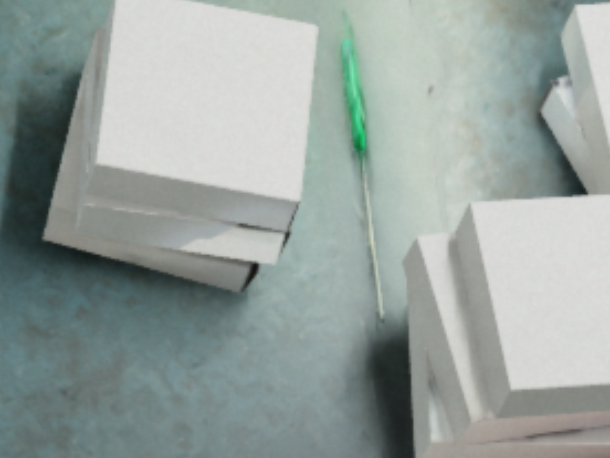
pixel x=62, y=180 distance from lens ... 4.5 m
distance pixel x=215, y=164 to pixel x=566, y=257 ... 0.3 m
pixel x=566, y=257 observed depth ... 4.4 m
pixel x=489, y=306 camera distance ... 4.4 m
